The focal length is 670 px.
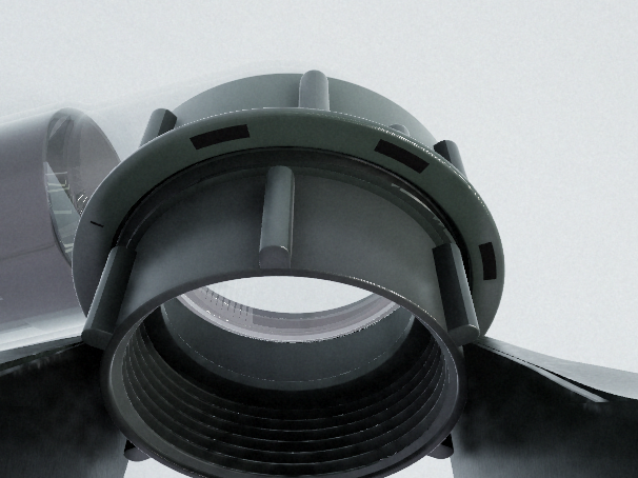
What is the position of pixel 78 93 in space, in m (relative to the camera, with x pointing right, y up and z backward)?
(-0.067, 0.041, -0.188)

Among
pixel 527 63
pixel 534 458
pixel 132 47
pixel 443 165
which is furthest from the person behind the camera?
pixel 527 63

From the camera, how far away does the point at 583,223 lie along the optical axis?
0.875 feet

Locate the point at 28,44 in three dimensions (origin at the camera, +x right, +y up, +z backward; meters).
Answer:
(-0.079, 0.053, -0.182)

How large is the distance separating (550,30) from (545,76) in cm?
1.8

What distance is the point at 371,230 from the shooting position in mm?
86

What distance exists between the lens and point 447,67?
0.779 ft

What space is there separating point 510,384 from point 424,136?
44mm

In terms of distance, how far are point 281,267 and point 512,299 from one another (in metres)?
0.194

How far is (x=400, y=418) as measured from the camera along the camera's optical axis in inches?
4.26

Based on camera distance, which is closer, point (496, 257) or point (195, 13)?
point (496, 257)

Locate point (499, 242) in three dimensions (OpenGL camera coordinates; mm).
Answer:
(27, -1, -100)

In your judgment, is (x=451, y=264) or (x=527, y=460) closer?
(x=527, y=460)

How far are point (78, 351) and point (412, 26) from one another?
0.587 ft

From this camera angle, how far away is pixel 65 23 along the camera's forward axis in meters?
0.186

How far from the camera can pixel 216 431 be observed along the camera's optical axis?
0.112 metres

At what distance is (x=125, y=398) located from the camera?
9.6 centimetres

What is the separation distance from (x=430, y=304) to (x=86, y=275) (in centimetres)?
5.4

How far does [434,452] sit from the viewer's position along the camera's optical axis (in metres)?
0.102

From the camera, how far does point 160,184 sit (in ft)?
0.318

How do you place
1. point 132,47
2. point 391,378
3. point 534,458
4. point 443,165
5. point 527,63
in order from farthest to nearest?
point 527,63
point 132,47
point 391,378
point 443,165
point 534,458

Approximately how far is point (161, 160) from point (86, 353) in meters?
0.028

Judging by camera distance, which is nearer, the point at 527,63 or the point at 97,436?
the point at 97,436
